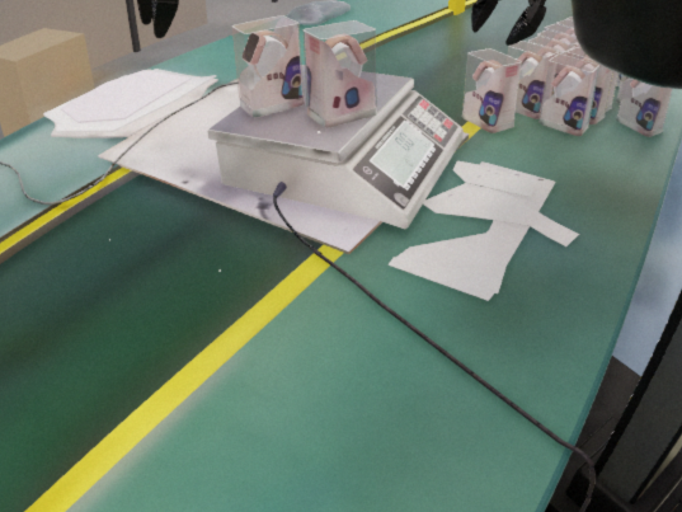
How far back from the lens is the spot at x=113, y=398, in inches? roughly 23.2 inches
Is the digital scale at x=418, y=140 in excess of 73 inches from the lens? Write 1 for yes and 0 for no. 0
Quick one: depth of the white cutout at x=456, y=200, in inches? roughly 33.2 inches
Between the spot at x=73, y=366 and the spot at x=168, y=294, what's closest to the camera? the spot at x=73, y=366
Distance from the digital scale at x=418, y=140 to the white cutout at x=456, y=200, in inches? roughly 4.5 inches
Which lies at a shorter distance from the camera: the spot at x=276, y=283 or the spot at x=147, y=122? the spot at x=276, y=283
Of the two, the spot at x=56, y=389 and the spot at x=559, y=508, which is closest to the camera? the spot at x=56, y=389
